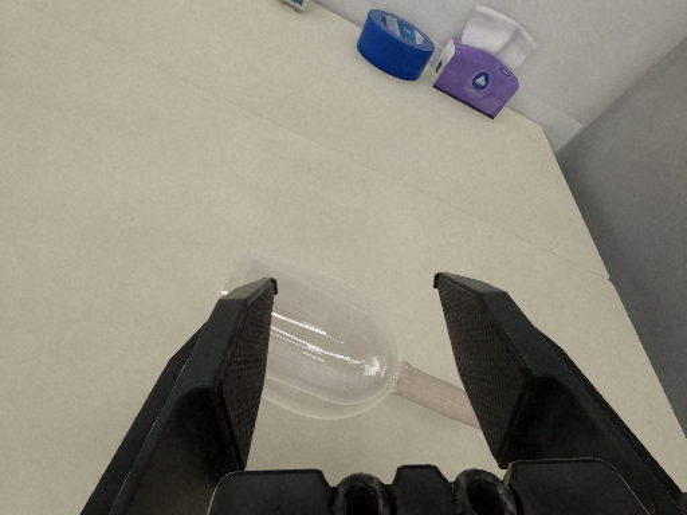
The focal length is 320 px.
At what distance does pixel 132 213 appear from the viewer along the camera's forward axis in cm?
20.7

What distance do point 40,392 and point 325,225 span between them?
0.191 m

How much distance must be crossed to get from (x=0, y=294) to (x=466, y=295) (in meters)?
0.212

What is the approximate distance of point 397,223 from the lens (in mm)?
303

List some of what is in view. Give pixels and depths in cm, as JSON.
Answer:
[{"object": "purple tissue pack", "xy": [468, 63], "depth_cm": 51.9}, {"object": "blue tape roll", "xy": [401, 46], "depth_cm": 47.5}]

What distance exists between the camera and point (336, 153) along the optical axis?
331 mm

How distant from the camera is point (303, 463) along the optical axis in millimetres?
164

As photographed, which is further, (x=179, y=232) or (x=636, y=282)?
(x=636, y=282)

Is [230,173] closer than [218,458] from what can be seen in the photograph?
No

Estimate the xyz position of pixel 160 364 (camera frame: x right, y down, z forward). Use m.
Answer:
(-0.094, 0.055, 0.165)

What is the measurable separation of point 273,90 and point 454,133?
26.6 cm

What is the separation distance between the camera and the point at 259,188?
26.2 centimetres

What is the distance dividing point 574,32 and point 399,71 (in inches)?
12.47

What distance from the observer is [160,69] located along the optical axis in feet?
0.995

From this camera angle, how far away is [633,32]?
528 millimetres

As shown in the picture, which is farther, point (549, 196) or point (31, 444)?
point (549, 196)

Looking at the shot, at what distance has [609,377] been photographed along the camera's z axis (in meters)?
0.289

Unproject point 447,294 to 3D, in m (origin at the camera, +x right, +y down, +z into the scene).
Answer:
(0.031, 0.011, 0.096)
